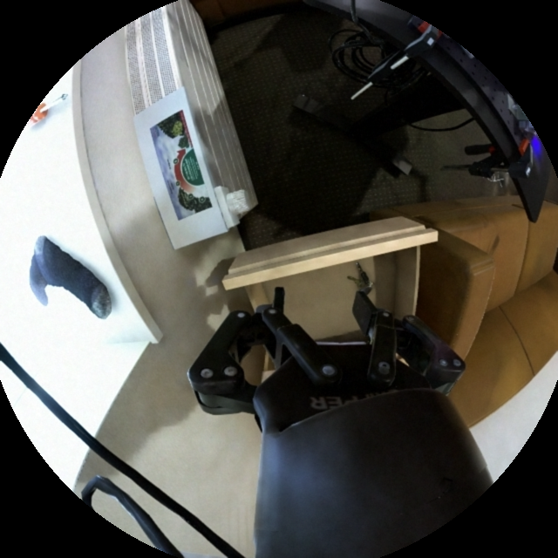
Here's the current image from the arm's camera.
Q1. What depth would a depth sensor at the camera report for point (132, 377)? A rough figure will do.
A1. 20 cm

Q2. Is it more than 52 cm from the camera to point (200, 105)? Answer yes or no.
A2. No

Q3. Which is further off, point (169, 195) or point (108, 183)?
A3. Point (169, 195)

Q4. how far is it point (200, 105) to point (169, 195)
A rough figure will do.
A4. 22 cm

Q5. What depth does the camera see point (221, 212) at? A rough figure will do.
A5. 33 cm

Q6. Q: distance between point (108, 183) and point (361, 392)? A rough figure will do.
A6. 37 cm

